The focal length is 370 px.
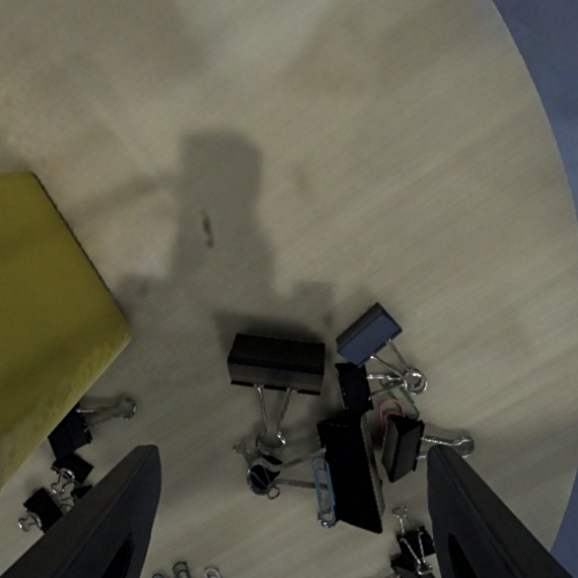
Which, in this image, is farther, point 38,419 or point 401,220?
point 401,220

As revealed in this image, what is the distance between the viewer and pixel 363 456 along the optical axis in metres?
0.22

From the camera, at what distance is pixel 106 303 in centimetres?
21.7

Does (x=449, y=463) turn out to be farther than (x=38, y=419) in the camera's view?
No

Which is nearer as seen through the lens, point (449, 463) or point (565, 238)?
point (449, 463)

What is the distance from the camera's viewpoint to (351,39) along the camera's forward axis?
0.507 ft

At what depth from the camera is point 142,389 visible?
0.818ft

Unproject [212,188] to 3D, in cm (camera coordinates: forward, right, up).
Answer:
(19.3, -4.0, 5.9)

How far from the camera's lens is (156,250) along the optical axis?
0.21 m

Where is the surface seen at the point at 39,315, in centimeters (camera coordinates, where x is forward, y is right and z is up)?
(17.5, -10.9, -0.6)

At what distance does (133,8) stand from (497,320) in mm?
253

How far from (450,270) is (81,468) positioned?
0.838 ft

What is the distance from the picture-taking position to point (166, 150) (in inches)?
7.37

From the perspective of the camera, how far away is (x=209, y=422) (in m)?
0.25

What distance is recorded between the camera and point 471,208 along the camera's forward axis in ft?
0.60

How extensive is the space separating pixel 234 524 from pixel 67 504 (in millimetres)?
110

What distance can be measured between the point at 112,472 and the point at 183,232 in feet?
0.46
